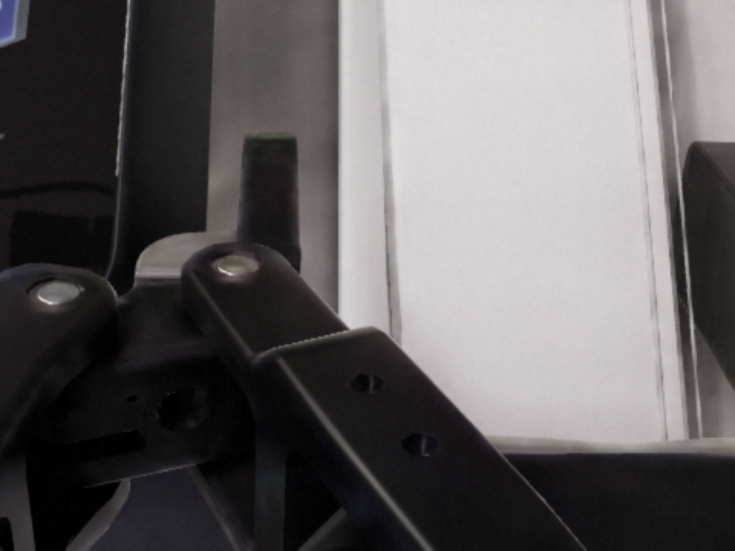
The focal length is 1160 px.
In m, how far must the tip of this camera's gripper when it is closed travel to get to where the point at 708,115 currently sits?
0.051

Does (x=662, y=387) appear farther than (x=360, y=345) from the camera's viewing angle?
Yes

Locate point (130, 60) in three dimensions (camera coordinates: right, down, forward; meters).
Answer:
(-0.033, -0.030, 0.162)

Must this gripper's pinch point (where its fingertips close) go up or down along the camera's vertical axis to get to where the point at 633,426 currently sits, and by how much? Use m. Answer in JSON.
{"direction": "down", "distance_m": 0.033}

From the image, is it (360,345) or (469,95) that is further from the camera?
(469,95)

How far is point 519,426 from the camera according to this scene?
153 millimetres

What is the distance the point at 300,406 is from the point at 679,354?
0.076 meters

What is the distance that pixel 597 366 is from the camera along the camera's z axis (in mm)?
155

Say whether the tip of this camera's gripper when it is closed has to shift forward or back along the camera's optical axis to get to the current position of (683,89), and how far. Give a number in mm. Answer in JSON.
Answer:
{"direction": "forward", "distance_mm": 28}

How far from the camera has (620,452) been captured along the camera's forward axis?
10.4 cm

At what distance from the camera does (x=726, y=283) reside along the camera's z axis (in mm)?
154

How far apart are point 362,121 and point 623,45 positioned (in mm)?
66

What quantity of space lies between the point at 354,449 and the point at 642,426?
0.239ft

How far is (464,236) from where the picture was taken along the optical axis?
0.528ft

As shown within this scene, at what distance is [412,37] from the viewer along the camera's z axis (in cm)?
17.1

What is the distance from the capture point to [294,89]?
23.6 centimetres

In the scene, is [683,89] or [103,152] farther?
[683,89]

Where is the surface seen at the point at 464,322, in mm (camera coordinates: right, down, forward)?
(13, 6, 157)

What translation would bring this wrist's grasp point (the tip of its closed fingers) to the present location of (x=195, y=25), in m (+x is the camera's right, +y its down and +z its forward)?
(-0.043, -0.025, 0.003)

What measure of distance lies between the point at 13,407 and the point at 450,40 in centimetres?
9.4

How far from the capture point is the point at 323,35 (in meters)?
0.240

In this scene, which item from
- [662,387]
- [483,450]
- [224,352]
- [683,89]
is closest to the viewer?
[483,450]

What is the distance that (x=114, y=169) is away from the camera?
15.7 centimetres

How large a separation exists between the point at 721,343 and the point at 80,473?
0.085 meters

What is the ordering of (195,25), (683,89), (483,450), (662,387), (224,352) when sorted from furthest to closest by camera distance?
(683,89), (195,25), (662,387), (224,352), (483,450)

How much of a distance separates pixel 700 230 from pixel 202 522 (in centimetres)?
21.3

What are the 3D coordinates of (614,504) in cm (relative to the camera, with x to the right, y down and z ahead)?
(2.0, 1.9, 9.7)
